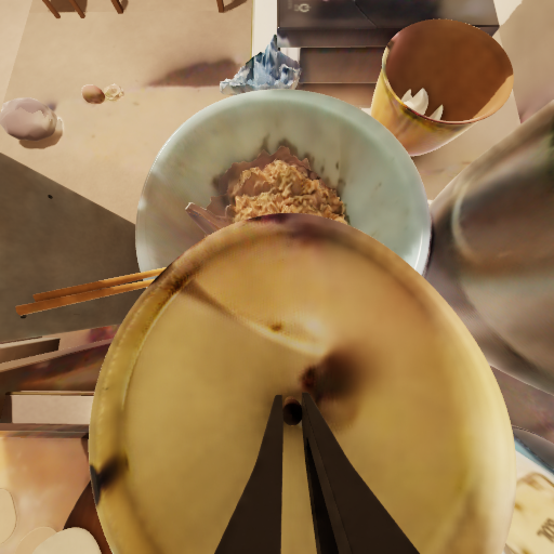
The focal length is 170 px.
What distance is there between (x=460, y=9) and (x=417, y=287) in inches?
22.43

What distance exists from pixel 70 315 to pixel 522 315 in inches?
17.93

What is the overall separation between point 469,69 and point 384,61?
178mm

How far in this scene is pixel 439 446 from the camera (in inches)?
3.34

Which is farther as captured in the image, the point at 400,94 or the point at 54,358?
the point at 54,358

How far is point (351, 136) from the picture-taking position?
0.230m

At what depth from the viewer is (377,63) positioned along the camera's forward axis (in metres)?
0.335

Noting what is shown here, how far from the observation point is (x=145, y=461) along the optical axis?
0.086 metres

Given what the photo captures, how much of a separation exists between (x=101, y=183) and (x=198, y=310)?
6.130 feet

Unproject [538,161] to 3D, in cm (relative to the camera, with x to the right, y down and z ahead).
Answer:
(17.7, -7.8, 11.2)

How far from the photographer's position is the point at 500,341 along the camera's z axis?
0.475 ft

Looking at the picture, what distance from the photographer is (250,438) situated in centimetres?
8.4

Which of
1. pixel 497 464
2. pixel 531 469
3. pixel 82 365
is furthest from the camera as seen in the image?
pixel 82 365

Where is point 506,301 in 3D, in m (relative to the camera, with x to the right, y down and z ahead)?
(0.178, 0.019, 0.128)

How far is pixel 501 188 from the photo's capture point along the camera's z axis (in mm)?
129

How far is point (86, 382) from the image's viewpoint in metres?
0.841

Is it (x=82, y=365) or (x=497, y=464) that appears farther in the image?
(x=82, y=365)
